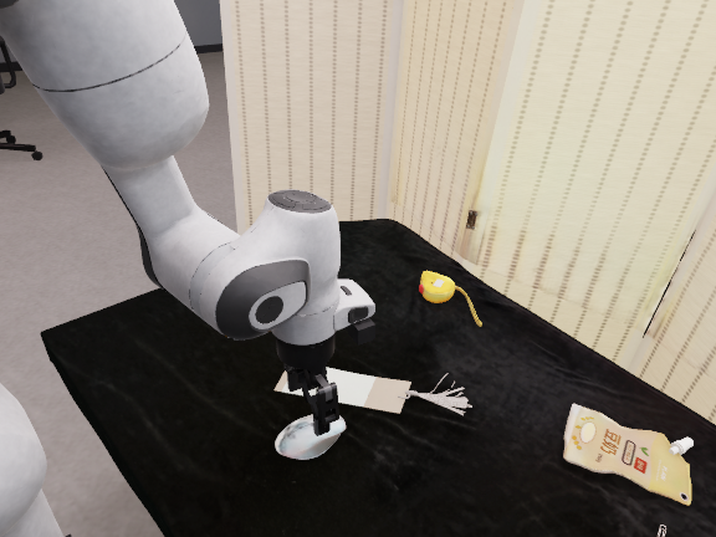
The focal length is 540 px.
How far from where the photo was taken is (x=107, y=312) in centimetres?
105.3

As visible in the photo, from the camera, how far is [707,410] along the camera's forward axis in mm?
1153

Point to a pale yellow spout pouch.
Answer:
(594,441)

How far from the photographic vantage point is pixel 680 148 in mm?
1087

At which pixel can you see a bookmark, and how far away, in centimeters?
(387,388), 90.0 centimeters

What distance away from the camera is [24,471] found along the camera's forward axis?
35.7 centimetres

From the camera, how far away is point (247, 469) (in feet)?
2.526

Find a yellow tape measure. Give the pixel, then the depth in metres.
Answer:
(441, 284), 1.111 metres

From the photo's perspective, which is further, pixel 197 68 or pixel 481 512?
pixel 481 512

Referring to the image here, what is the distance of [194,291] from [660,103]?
3.246 ft

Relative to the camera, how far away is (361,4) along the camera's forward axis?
1.394 meters

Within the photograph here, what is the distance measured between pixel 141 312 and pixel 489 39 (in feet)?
2.897

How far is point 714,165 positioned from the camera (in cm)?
109.6

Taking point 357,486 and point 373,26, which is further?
point 373,26

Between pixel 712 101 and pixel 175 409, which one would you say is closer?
pixel 175 409

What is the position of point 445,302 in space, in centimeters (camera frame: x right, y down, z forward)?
(18.5, 7.2, 111.5)

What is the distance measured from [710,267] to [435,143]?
2.304 feet

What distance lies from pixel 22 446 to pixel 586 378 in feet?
2.808

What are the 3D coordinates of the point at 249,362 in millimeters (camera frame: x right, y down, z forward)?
(-188, 164, 950)

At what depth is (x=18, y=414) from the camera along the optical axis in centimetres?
37.7
